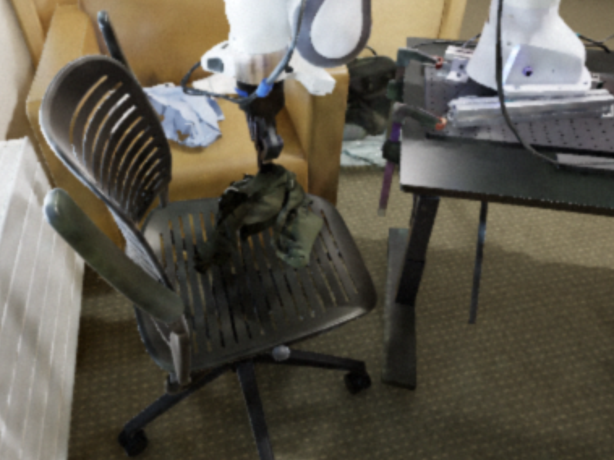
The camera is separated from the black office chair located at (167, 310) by 665 millimeters.
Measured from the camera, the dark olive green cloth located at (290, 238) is 918 millimeters away.
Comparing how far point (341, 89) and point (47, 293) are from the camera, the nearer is point (47, 293).
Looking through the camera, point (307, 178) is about 1461 millimeters away.
